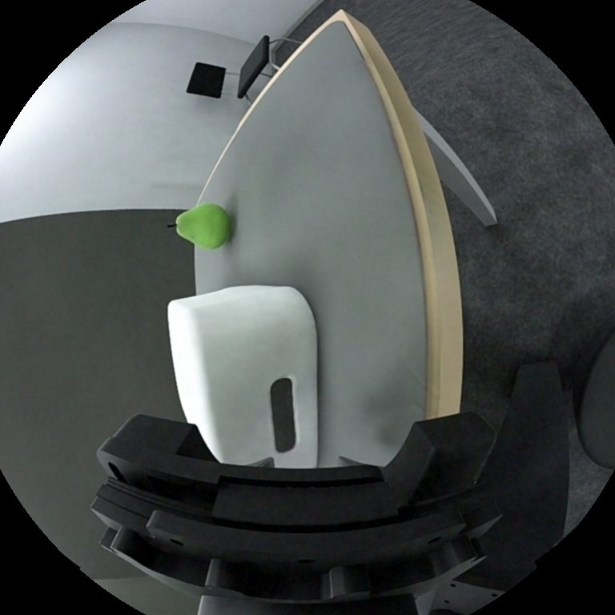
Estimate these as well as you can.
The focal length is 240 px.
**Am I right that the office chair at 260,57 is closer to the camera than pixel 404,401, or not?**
No.

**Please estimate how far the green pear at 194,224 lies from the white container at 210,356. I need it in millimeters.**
Approximately 225 millimetres.

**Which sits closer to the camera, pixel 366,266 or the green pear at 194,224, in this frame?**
Pixel 366,266.

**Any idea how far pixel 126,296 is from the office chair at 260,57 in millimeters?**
Approximately 1641 millimetres.

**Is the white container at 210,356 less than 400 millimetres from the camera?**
Yes.

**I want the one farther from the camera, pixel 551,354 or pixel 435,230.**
Pixel 551,354.

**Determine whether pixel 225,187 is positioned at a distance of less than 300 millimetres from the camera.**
No.

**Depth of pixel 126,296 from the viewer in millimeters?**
Approximately 627 millimetres.

